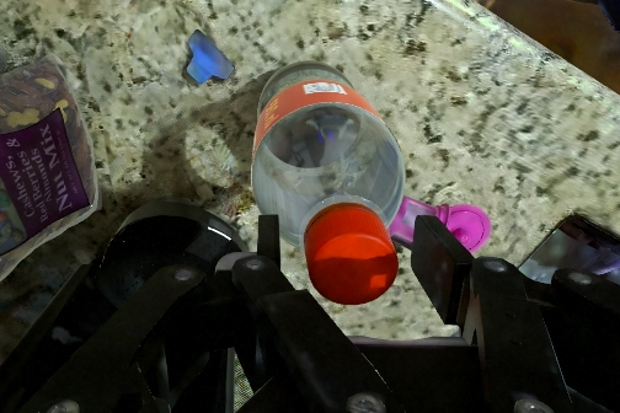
Aligning the TCP with the clear plastic bottle at (302, 170) requires a shift to the left.
To line the gripper up with the blue clip, it should move 6.8 cm to the left and 5.6 cm up.
To bring the fingertips to the spot at pixel (3, 33), the gripper must move 22.0 cm to the left, 7.1 cm up and 18.9 cm forward.
Measured at the fingertips, my distance to the spot at pixel (10, 338) is 41.5 cm.
To point straight at the clear plastic bottle at (302, 170), the robot's hand shifts in its camera picture up.
Moving straight along its axis, the tool tip reaches the level of the blue clip after 18.4 cm.
